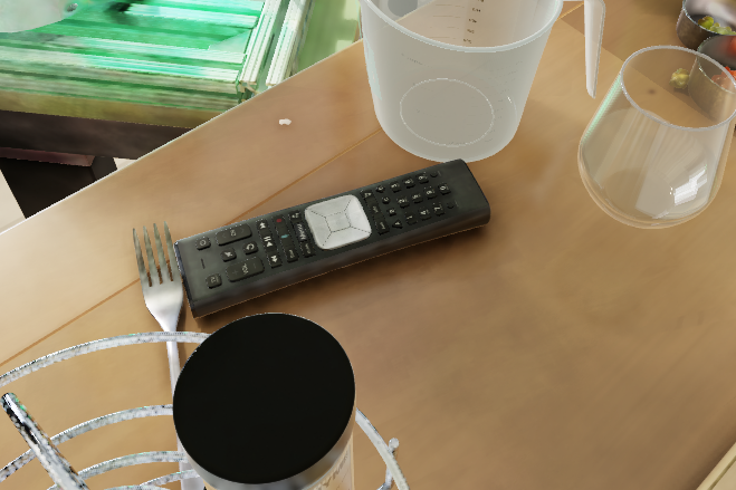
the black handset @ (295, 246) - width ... 47 mm
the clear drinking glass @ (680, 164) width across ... 85 mm
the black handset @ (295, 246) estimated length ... 189 mm
